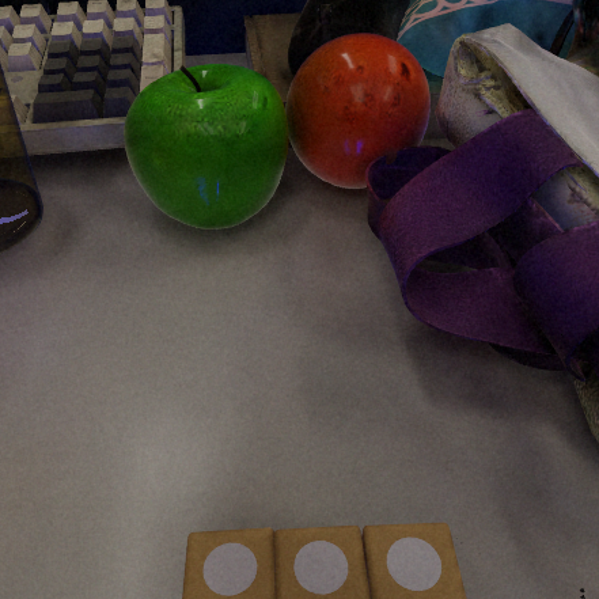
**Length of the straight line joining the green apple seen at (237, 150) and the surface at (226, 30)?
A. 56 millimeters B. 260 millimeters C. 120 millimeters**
B.

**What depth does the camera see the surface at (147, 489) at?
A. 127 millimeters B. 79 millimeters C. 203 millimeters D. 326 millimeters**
C.

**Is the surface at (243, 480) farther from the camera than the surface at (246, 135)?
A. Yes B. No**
B.

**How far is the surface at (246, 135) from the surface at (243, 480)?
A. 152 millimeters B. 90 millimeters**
A.

